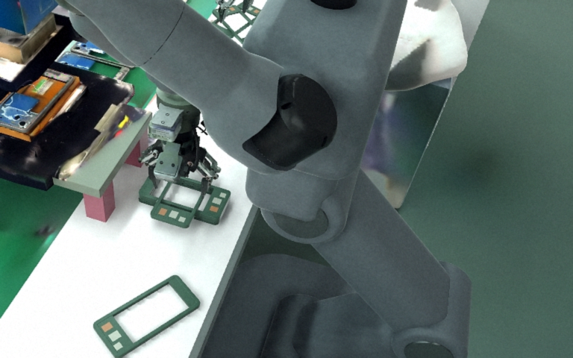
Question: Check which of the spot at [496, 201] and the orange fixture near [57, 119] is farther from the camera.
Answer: spot at [496, 201]

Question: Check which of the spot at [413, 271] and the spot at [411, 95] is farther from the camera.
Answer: spot at [411, 95]

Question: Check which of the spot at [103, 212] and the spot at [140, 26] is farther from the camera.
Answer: spot at [103, 212]

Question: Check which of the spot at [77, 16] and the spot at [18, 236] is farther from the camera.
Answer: spot at [18, 236]

